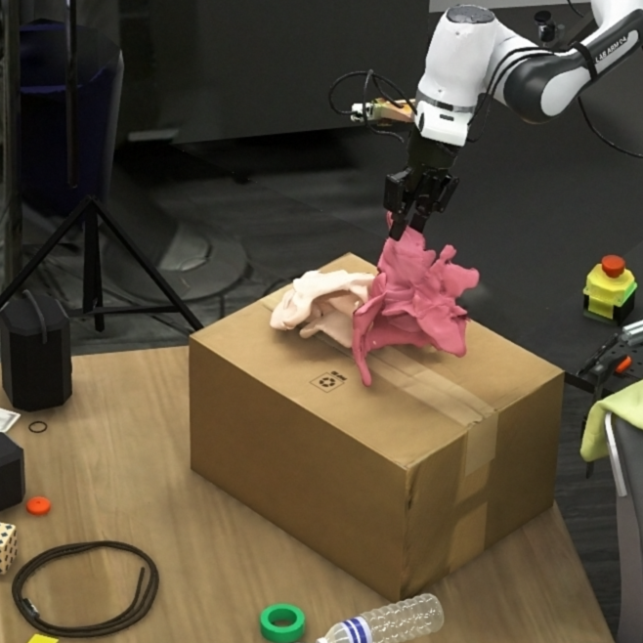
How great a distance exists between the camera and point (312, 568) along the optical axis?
4314 millimetres

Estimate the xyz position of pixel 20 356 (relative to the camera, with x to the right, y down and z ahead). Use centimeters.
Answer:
(-48.5, 5.6, 456.7)

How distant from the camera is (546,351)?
4726 mm

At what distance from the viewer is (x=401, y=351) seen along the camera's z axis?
4.344m

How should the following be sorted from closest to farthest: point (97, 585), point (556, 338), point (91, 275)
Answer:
point (97, 585)
point (556, 338)
point (91, 275)

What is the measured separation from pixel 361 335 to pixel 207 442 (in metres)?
0.375

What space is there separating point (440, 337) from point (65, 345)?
725 millimetres

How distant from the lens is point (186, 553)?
4337 mm

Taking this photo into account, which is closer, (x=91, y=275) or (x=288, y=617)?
(x=288, y=617)

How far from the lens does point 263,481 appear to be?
437.6 cm

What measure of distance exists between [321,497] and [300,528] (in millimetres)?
96

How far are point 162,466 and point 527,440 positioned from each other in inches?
23.77

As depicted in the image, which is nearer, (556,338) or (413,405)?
(413,405)

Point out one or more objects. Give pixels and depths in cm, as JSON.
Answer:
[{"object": "peach cloth", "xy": [314, 290], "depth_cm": 430.1}, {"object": "large black speaker", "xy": [28, 338], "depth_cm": 454.4}, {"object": "plastic water bottle", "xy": [378, 621], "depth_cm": 412.7}, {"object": "stop button", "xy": [608, 294], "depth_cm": 476.7}, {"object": "pink cloth", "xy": [405, 291], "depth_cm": 417.5}]

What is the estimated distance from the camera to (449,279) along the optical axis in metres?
4.139

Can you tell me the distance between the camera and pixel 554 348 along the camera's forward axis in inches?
186.37

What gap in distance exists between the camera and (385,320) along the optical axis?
430.2 cm

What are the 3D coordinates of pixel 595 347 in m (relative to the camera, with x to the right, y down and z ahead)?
(0.458, 0.043, 4.740)
